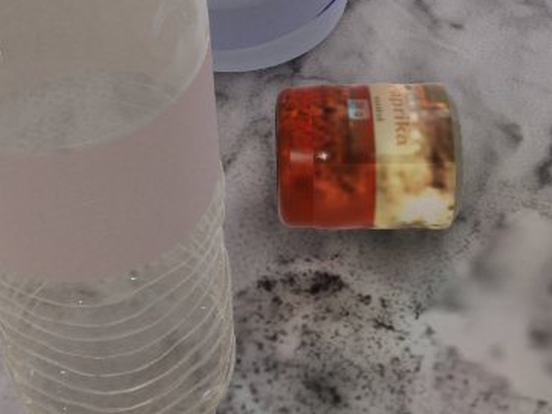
Guess how far the small jar near (x=379, y=181) is from the lens. In cm, please. Number only. 33.1
I'm about to grab the small jar near (x=379, y=181). How wide is it? In cm, please. Number only. 4.3
